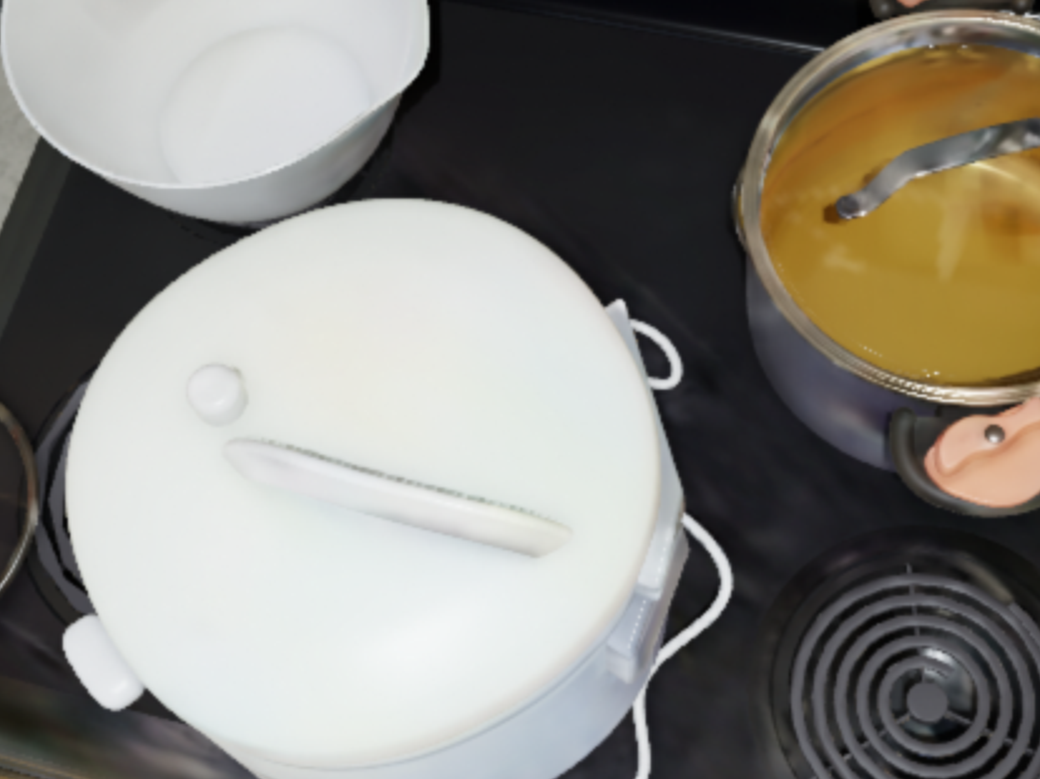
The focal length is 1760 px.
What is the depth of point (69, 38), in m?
1.075
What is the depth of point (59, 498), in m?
1.040
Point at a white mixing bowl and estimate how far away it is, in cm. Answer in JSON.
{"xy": [224, 101], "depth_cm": 113.5}
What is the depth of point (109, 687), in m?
0.752
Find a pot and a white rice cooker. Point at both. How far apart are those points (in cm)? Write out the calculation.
Pot: at (898, 433), depth: about 84.7 cm
White rice cooker: at (481, 463), depth: about 74.0 cm
Gap across the image: about 20.1 cm
Depth gap = 84.7 - 74.0 = 10.7 cm
Distance = sqrt(gap across the image^2 + depth gap^2) = sqrt(20.1^2 + 10.7^2) = 22.8 cm
